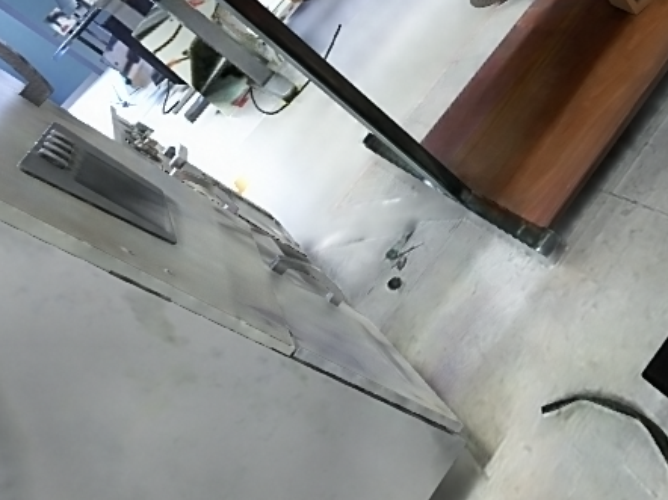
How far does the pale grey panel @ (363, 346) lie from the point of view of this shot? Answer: 0.629 m
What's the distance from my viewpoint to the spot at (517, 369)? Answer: 0.664 m
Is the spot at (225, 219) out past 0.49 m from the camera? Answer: yes
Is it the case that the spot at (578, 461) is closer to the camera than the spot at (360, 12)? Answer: yes
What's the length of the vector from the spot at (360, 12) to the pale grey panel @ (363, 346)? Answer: 1.522 m
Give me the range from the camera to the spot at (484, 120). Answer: 0.887 m
